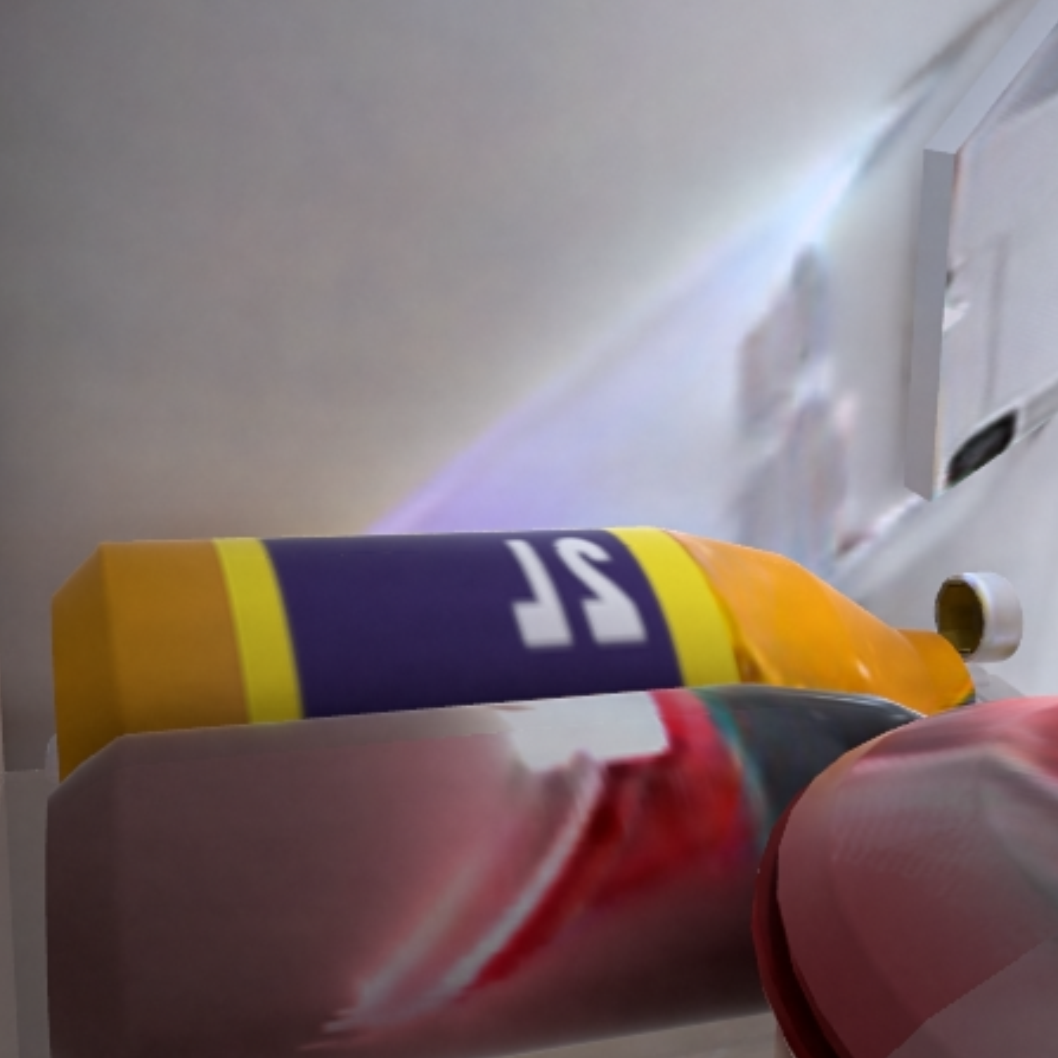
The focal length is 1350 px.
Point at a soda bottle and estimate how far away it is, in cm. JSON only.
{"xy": [377, 945], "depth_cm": 27.3}
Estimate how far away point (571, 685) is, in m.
0.354
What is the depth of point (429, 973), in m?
0.276
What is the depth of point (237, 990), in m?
0.263
